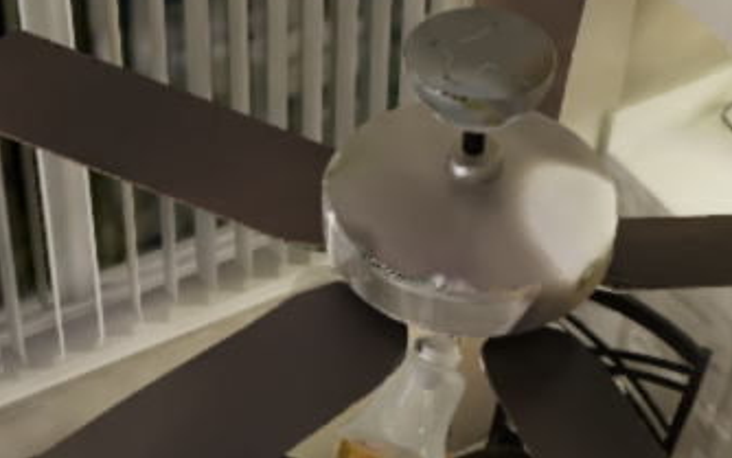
The ceiling fan blades at [332, 345] has a depth from the camera of 181 centimeters.
When the spot at pixel [408, 259] and the spot at pixel [66, 9] are compared by distance to the camera, the closer is the spot at pixel [408, 259].
Between the spot at pixel [367, 275] and the spot at pixel [202, 77], the greater distance from the camera belongs to the spot at pixel [202, 77].
Ranking the spot at pixel [143, 296] and the spot at pixel [310, 204] by depth, the farther comes out as the spot at pixel [143, 296].
The spot at pixel [93, 130] appears at a camera distance of 206 centimeters.
